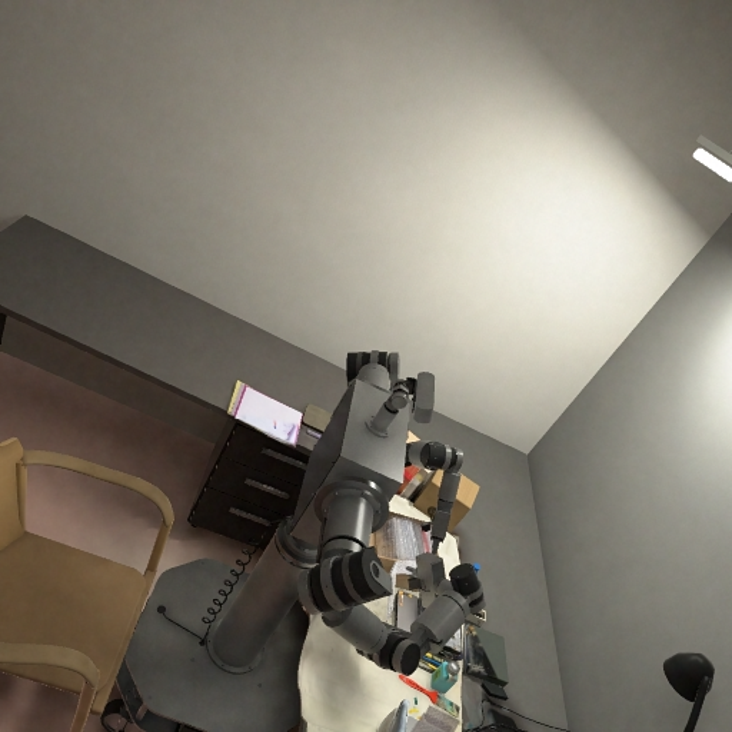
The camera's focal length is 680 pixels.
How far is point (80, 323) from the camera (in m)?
2.488
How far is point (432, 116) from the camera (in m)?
2.471
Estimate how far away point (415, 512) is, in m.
2.533
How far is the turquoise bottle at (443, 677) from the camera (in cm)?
207.9
